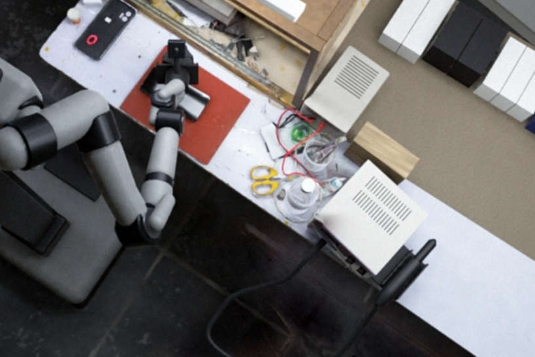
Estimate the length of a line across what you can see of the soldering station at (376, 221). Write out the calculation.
Real span ≈ 22.4 cm
Endpoints: (341, 260), (404, 192)
Span in the image = √((404 − 341)² + (260 − 192)²) = 93 px
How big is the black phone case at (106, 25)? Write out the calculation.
Real span ≈ 17.8 cm
Endpoints: (84, 54), (125, 3)
Span in the image = √((125 − 84)² + (54 − 3)²) = 65 px
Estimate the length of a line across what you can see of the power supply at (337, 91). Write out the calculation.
Real span ≈ 12.1 cm
Endpoints: (322, 80), (363, 110)
Span in the image = √((363 − 322)² + (110 − 80)²) = 51 px
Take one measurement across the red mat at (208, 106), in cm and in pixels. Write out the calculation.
Real span ≈ 20.8 cm
Endpoints: (181, 149), (225, 82)
Span in the image = √((225 − 181)² + (149 − 82)²) = 80 px
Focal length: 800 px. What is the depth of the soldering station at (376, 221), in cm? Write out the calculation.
Depth = focal length × real span ÷ span in the image = 800 × 22.4 ÷ 93 = 192.7 cm
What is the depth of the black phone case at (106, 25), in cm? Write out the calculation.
Depth = focal length × real span ÷ span in the image = 800 × 17.8 ÷ 65 = 219.1 cm
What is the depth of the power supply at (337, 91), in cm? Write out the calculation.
Depth = focal length × real span ÷ span in the image = 800 × 12.1 ÷ 51 = 189.8 cm
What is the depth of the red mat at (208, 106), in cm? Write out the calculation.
Depth = focal length × real span ÷ span in the image = 800 × 20.8 ÷ 80 = 208.0 cm
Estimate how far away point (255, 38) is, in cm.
206.2
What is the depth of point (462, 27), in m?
2.01
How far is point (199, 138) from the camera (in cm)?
200.9
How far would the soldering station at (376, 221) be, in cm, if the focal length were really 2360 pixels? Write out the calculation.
Depth = focal length × real span ÷ span in the image = 2360 × 22.4 ÷ 93 = 568.4 cm
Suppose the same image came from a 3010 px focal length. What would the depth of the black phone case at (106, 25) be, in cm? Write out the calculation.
Depth = focal length × real span ÷ span in the image = 3010 × 17.8 ÷ 65 = 824.3 cm
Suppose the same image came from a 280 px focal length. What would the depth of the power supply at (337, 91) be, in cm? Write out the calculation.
Depth = focal length × real span ÷ span in the image = 280 × 12.1 ÷ 51 = 66.4 cm
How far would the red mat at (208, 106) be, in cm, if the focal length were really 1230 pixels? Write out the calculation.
Depth = focal length × real span ÷ span in the image = 1230 × 20.8 ÷ 80 = 319.8 cm
